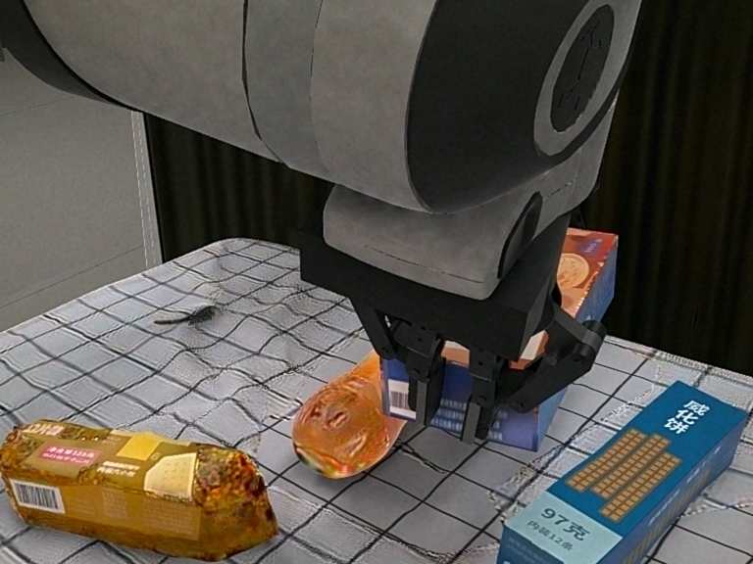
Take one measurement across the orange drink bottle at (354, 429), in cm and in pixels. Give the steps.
Real span ≈ 6.3 cm
Opposite edges: (323, 386), (378, 461)
Span in pixels = sqrt((378 - 323)^2 + (461 - 386)^2) = 93 px
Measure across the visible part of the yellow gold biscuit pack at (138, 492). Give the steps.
Real span ≈ 7.2 cm
Opposite edges: (128, 547), (151, 431)
Span in pixels = sqrt((151 - 128)^2 + (547 - 431)^2) = 118 px
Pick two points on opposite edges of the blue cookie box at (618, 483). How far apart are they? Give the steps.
Real span ≈ 6.3 cm
Opposite edges: (593, 453), (661, 535)
Span in pixels = sqrt((661 - 593)^2 + (535 - 453)^2) = 107 px
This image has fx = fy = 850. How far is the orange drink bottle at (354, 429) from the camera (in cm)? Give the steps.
Distance from the camera = focal length * real span / span in pixels = 850 * 6.3 / 93 = 57.6 cm
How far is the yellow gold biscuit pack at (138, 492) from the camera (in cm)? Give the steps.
Distance from the camera = focal length * real span / span in pixels = 850 * 7.2 / 118 = 51.9 cm
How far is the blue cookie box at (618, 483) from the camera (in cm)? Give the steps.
Distance from the camera = focal length * real span / span in pixels = 850 * 6.3 / 107 = 50.0 cm
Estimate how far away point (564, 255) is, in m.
0.57
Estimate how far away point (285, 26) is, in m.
0.19
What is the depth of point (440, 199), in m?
0.21
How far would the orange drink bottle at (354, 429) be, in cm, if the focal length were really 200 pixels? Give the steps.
Distance from the camera = focal length * real span / span in pixels = 200 * 6.3 / 93 = 13.5 cm
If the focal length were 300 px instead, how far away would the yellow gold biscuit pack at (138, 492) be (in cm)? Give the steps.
Distance from the camera = focal length * real span / span in pixels = 300 * 7.2 / 118 = 18.3 cm
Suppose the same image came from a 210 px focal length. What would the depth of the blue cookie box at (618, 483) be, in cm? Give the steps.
Distance from the camera = focal length * real span / span in pixels = 210 * 6.3 / 107 = 12.4 cm
